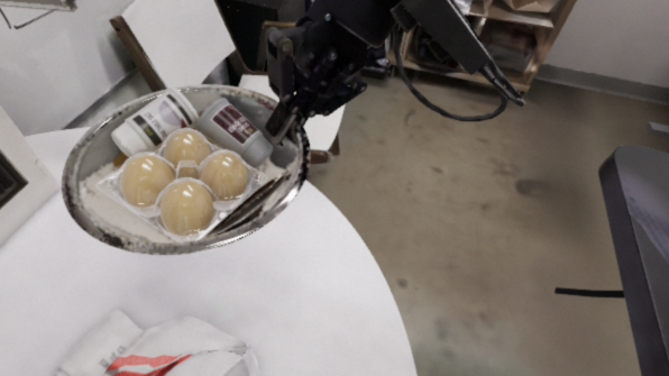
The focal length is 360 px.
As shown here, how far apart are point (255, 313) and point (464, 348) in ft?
3.13

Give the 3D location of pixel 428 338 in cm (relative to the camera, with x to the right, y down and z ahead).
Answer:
(30.8, 49.3, 120.8)

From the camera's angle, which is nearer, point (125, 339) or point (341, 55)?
point (341, 55)

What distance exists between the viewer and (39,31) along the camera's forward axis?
783 millimetres

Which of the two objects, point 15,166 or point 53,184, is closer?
point 15,166

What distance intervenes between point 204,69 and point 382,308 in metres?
1.08

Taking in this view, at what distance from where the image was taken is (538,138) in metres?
1.92

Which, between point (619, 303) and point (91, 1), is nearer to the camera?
point (91, 1)

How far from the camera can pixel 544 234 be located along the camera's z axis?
1517 mm

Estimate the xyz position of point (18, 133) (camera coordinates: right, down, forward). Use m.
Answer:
(-0.433, -0.076, 0.496)

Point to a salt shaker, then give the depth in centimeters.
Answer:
(143, 129), 32.0 centimeters

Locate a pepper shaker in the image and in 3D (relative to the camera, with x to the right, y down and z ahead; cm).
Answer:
(218, 127), at (-11.1, -5.8, 34.4)

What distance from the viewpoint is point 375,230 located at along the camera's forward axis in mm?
1468

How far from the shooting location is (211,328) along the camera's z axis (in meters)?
0.42

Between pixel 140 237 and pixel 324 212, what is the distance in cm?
31.9

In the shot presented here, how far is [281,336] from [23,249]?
15.14 inches

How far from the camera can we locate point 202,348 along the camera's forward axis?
15.78 inches

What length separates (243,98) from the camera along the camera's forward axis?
374 mm

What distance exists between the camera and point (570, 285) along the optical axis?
1.37 meters
